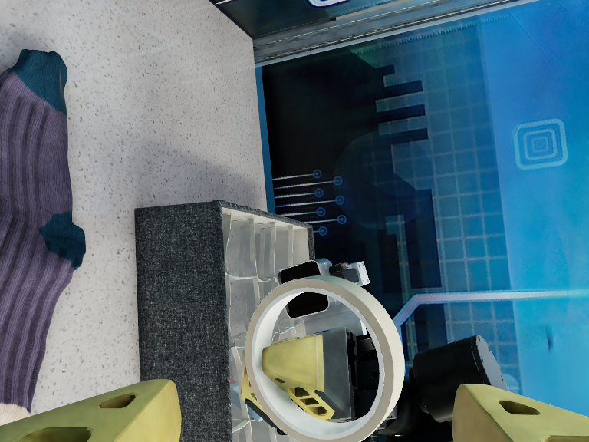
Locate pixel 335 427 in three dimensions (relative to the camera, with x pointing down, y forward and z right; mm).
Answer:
(116, 256, 23)

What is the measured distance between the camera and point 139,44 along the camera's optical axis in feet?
1.754

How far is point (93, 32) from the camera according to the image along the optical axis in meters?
0.463

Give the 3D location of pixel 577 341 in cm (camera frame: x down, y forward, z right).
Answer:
(19.4, 72.9, 45.5)

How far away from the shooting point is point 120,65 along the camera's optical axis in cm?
49.8

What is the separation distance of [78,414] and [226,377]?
0.387 m

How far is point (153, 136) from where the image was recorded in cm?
54.0

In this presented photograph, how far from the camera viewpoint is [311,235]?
29.54 inches

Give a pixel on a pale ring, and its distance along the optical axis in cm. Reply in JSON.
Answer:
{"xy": [374, 321], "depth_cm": 23.5}

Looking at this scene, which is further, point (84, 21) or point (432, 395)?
point (84, 21)

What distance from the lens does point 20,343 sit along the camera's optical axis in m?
0.341

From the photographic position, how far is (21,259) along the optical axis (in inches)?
13.46

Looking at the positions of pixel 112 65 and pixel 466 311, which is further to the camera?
pixel 466 311

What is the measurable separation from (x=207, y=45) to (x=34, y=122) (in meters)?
0.387

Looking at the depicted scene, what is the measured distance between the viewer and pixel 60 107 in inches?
15.13

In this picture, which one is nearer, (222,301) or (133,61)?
(222,301)

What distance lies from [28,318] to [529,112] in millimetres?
759
